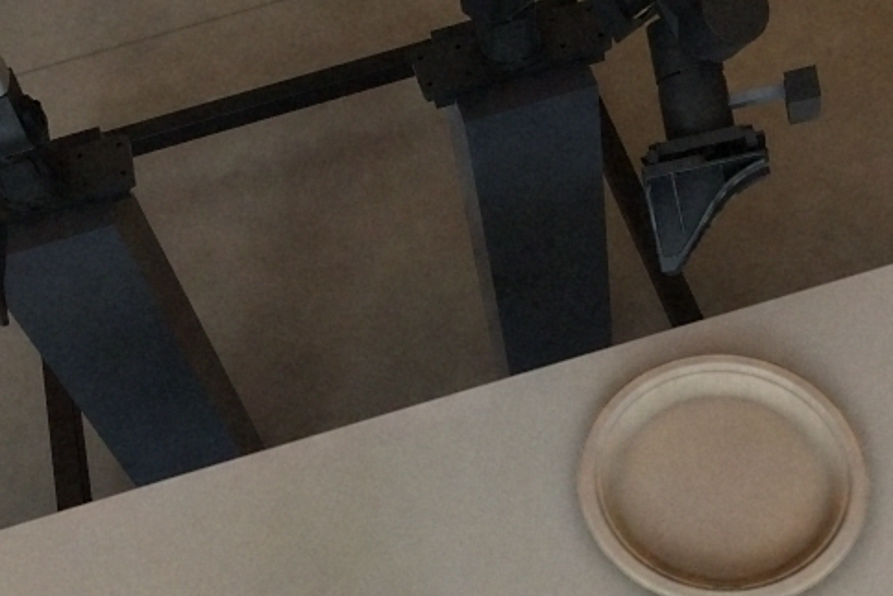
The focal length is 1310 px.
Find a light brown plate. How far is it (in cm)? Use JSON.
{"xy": [782, 502], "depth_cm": 103.7}
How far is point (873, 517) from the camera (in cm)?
102.2
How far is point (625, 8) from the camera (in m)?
1.058
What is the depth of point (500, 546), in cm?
104.7
